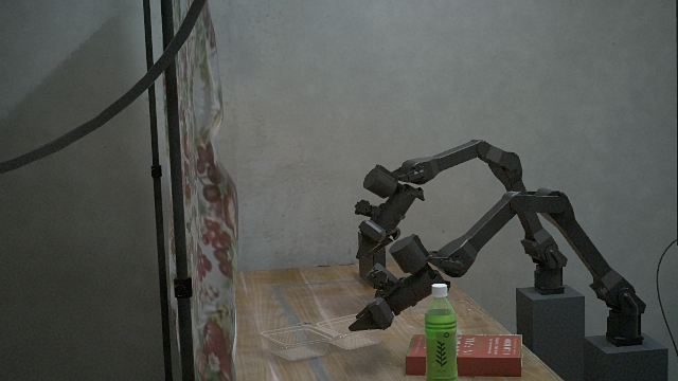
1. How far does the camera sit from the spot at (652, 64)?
3.63m.
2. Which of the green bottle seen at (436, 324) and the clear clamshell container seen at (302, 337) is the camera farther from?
The clear clamshell container.
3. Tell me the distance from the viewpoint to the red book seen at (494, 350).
2.48m.
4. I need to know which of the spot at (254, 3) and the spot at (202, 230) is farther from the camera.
The spot at (254, 3).
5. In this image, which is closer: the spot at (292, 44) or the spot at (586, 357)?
The spot at (586, 357).
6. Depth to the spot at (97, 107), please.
3.43m.
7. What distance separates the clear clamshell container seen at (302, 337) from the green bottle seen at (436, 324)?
0.49m.
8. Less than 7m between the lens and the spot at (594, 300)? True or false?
True.
